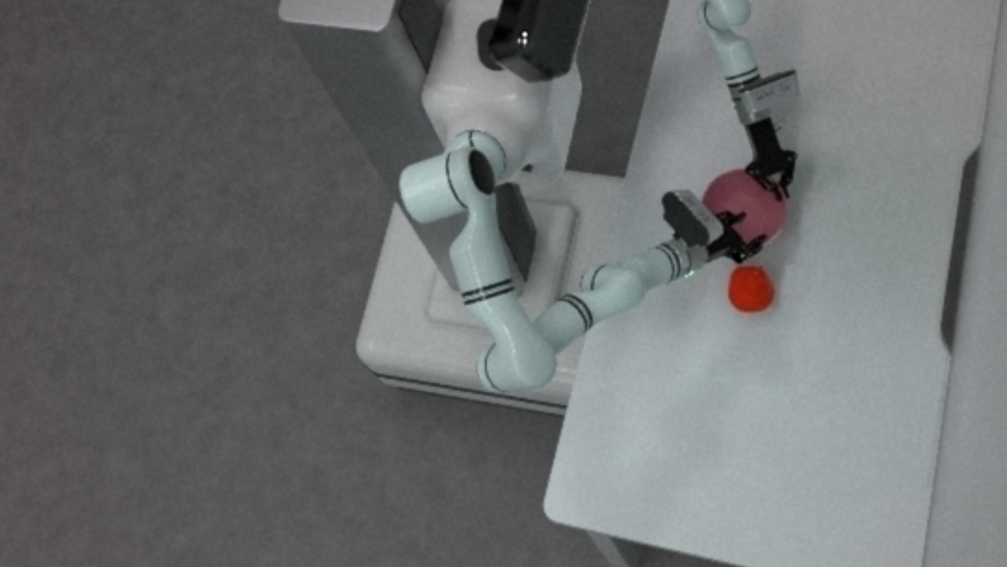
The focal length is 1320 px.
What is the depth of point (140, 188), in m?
3.359
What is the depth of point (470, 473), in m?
2.946
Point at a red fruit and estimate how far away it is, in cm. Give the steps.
Position in the image: (747, 290)
Opposite edges: (751, 265), (751, 312)
Span in the image = 312 - 265 = 47 px
Actual span ≈ 7.9 cm
Distance = focal length * actual span / span in the image = 1320 * 7.9 / 47 = 221.9 cm
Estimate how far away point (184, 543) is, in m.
2.966
